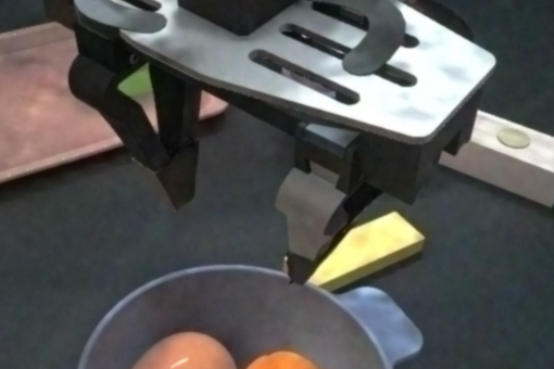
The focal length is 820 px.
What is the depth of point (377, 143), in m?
0.217
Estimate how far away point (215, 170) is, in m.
0.486
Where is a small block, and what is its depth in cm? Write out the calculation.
Position in the image: (491, 161)
Opposite edges: (496, 186), (520, 125)
Span in pixels = sqrt((520 - 496)**2 + (186 - 125)**2) = 66 px
Physical span ~ 4.1 cm
Distance = focal length * physical span / span in pixels = 820 * 4.1 / 66 = 50.9 cm
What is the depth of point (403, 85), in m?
0.241
